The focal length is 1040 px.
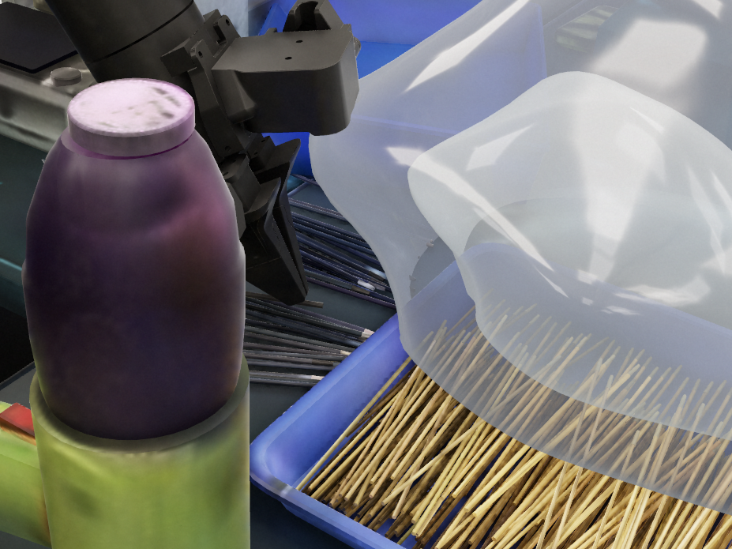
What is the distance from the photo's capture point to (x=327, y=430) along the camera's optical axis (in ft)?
1.55

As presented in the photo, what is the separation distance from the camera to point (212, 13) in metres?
0.48

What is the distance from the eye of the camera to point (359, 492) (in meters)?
0.44

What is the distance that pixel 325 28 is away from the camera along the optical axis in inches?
18.89

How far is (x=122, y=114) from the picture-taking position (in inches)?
10.16

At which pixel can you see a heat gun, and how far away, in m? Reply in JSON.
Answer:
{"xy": [91, 442], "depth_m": 0.289}

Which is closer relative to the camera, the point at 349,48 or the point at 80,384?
the point at 80,384

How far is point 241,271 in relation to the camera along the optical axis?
28.7 cm

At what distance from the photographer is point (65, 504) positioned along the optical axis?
305 mm

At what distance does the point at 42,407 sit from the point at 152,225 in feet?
0.25

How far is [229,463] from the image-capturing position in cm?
31.2

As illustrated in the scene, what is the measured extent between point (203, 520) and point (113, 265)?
0.10m

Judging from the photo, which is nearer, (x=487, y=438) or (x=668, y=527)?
(x=668, y=527)

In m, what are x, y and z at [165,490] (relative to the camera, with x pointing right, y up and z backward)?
(-0.058, -0.062, -0.298)

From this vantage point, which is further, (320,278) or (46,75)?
(46,75)

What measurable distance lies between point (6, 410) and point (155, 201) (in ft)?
0.46

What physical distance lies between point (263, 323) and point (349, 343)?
4.8 centimetres

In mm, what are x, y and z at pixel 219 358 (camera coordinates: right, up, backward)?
(-41, -23, -289)
